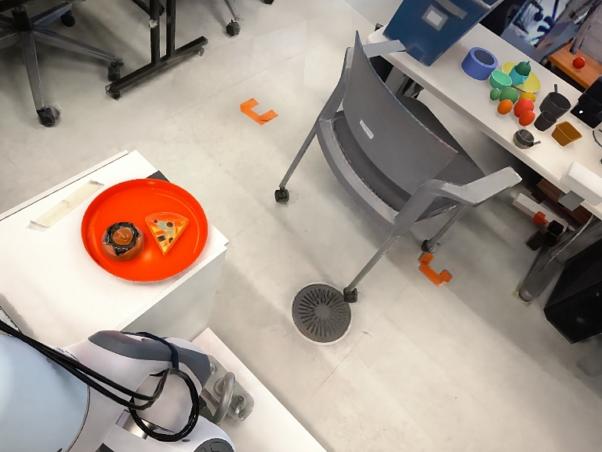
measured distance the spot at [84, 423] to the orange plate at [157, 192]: 0.42 meters.
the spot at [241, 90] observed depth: 2.10 meters.
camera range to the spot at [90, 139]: 1.73 meters.
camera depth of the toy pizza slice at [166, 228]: 0.68 meters.
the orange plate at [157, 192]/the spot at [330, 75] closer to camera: The orange plate at [157, 192].
